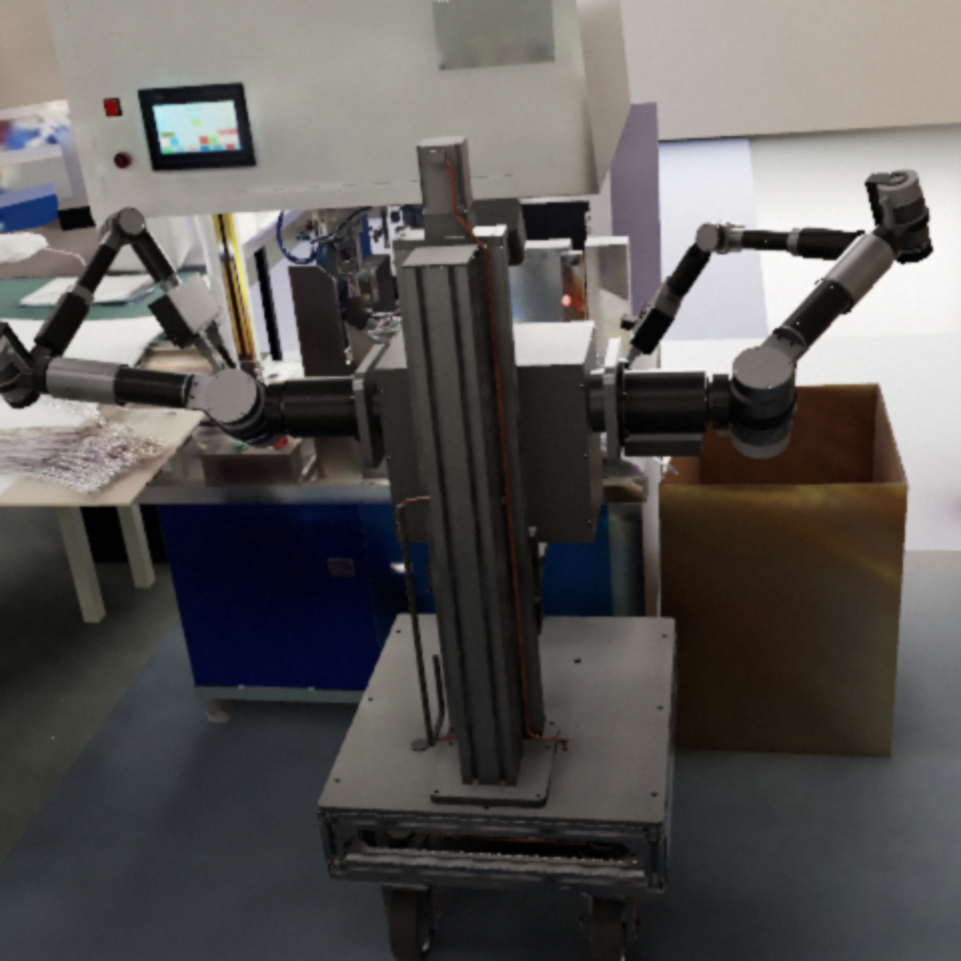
<question>Any idea how wide the black framed touch screen seen at <219, 137> is?
(A) 0.08m (B) 0.14m</question>
<answer>B</answer>
<question>Quick question, how long is the black framed touch screen seen at <219, 137>?
(A) 0.12m (B) 0.20m (C) 0.32m</question>
<answer>B</answer>
<question>Please report the distance between the lens and the black framed touch screen seen at <219, 137>.
(A) 4.04m (B) 0.68m (C) 2.23m (D) 1.23m</question>
<answer>C</answer>
